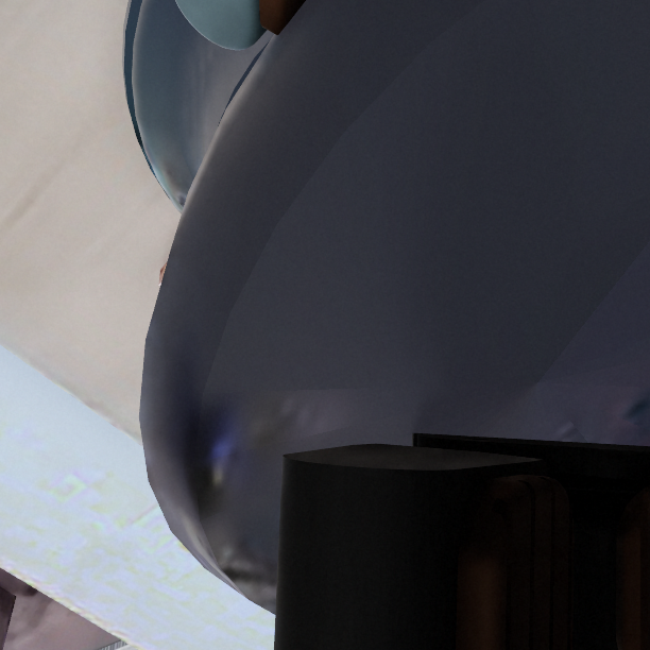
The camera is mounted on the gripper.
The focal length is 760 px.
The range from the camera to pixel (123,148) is 0.238 m.
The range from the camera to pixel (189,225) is 0.083 m.
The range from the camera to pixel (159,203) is 0.248 m.
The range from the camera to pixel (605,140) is 0.068 m.
